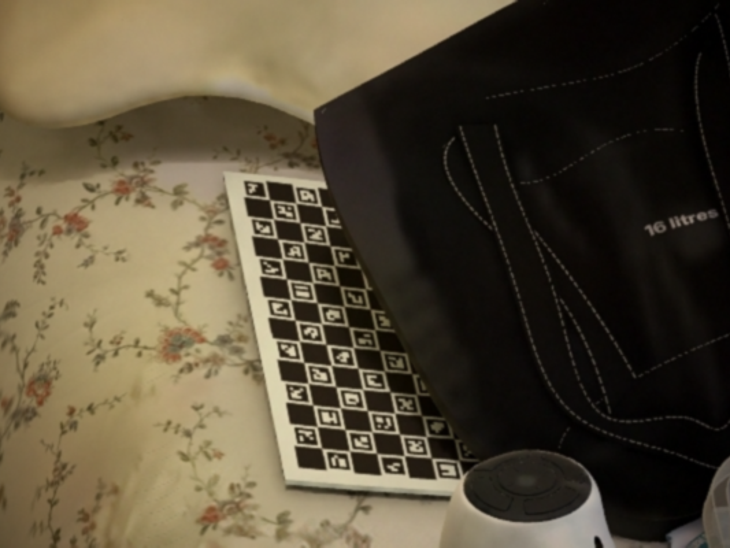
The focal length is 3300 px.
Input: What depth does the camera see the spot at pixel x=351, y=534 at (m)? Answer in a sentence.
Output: I'd say 2.26 meters.
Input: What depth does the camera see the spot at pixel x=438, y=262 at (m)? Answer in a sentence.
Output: I'd say 2.26 meters.
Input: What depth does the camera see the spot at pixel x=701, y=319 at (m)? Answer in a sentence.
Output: I'd say 2.29 meters.
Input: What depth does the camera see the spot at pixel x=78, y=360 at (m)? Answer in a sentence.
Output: I'd say 2.42 meters.
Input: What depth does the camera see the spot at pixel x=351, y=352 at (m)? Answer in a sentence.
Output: I'd say 2.37 meters.
